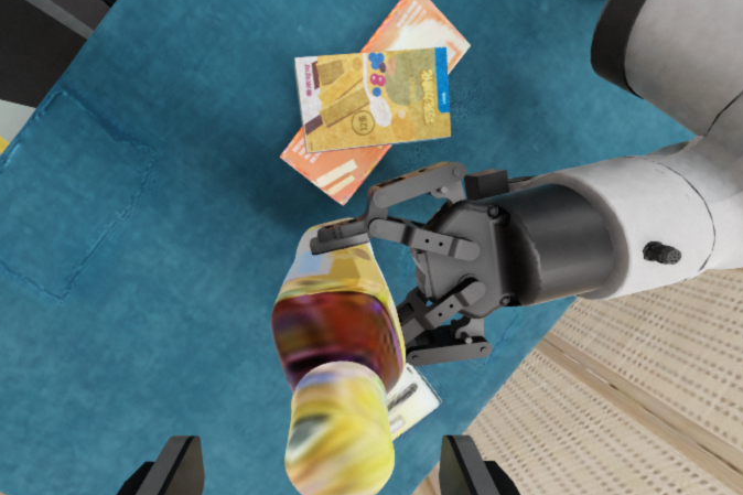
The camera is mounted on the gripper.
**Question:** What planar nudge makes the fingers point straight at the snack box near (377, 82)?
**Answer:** The offset is 1.8 inches to the right and 6.1 inches up.

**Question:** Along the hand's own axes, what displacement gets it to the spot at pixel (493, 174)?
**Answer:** In the gripper frame, the offset from the fingertips to the spot at pixel (493, 174) is 5.4 inches to the right, 2.7 inches up and 6.9 inches forward.

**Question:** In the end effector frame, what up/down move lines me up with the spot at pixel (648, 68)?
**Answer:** That's 5.4 inches up, gripper frame.

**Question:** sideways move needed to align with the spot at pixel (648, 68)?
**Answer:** It's 7.5 inches to the right.

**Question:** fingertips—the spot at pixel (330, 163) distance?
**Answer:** 10.2 inches, roughly.

